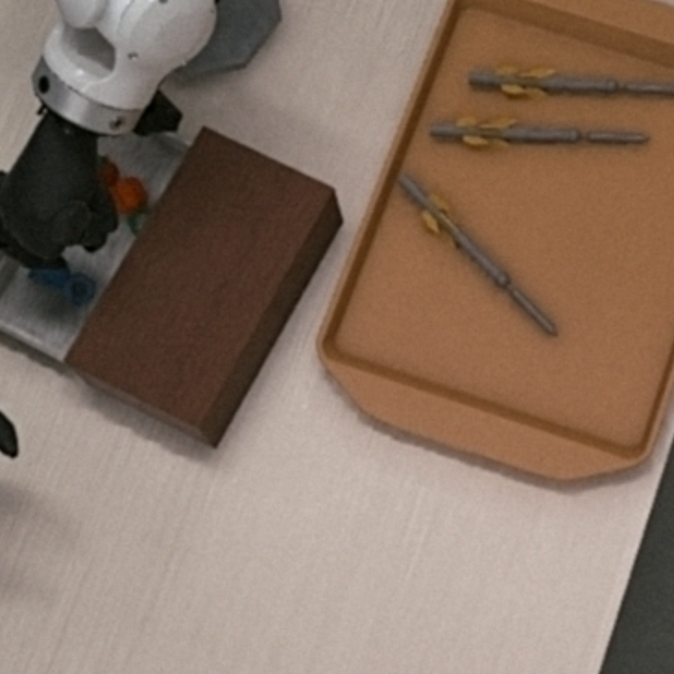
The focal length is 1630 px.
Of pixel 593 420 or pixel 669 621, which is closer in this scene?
pixel 593 420

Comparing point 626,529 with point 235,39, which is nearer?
point 626,529

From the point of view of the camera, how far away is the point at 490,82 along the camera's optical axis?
1400 millimetres

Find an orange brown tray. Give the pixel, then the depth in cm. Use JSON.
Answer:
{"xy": [556, 220], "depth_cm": 137.5}

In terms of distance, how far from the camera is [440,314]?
1363mm

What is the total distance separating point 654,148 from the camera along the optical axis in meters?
1.384

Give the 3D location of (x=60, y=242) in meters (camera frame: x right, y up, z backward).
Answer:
(-0.201, 0.069, -1.210)

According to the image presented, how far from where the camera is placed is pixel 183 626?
1.318 m

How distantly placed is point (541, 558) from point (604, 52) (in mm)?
448

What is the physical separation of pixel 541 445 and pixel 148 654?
1.162 feet

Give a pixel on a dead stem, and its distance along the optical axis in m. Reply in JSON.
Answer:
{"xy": [610, 85], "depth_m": 1.389}

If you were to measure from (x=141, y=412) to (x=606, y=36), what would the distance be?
515 mm

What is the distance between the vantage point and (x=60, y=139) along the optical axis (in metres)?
1.194

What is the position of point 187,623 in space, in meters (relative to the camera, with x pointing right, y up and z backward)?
(-0.119, -0.228, -1.319)

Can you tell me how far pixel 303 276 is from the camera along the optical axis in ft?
4.451

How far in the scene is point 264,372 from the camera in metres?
1.369

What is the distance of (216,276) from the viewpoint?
1.311 meters

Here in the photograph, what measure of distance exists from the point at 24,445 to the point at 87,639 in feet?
0.557

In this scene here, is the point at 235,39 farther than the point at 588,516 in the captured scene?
Yes
